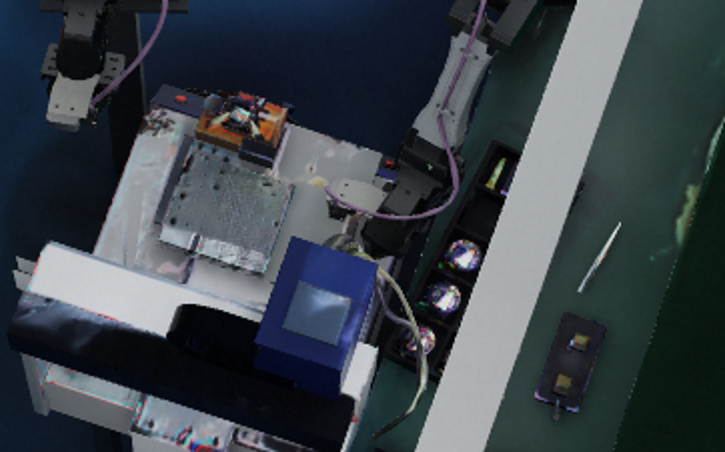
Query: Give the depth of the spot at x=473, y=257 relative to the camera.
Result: Roughly 4.38 m from the viewpoint.
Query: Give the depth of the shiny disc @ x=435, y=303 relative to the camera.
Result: Roughly 4.35 m from the viewpoint.
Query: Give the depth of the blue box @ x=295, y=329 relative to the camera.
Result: Roughly 3.95 m from the viewpoint.
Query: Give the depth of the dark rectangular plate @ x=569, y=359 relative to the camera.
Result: Roughly 4.33 m from the viewpoint.
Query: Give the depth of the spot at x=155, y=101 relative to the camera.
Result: Roughly 4.52 m from the viewpoint.
